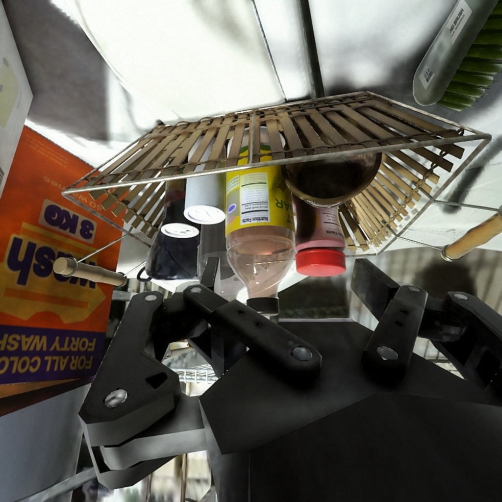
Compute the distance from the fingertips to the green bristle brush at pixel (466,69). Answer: 21.6 centimeters
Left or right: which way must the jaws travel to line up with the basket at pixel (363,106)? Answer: right
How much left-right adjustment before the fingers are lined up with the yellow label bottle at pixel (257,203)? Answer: left: 1.3 centimeters
